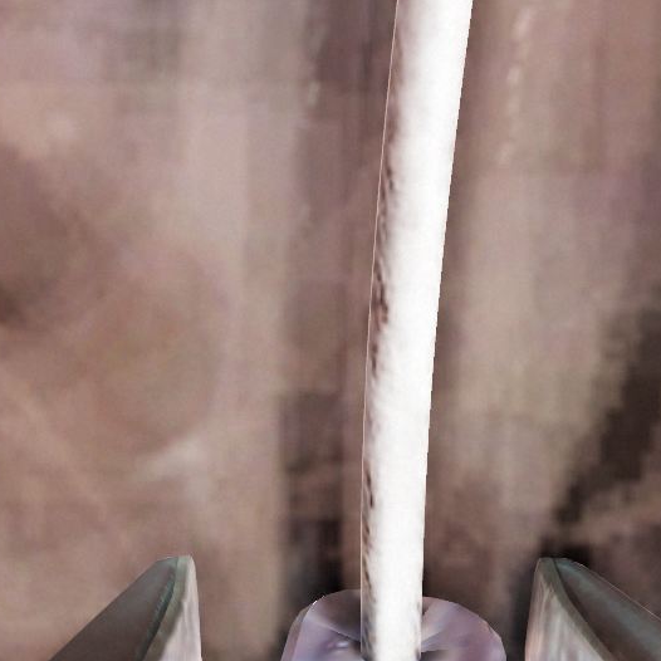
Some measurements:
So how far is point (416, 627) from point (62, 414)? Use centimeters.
4 centimeters.
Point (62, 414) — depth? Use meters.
0.08 meters.
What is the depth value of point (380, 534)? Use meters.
0.07 meters.
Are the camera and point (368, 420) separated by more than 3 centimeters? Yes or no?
Yes.
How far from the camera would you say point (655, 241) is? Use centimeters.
7 centimeters.
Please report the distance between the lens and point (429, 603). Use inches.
3 inches.
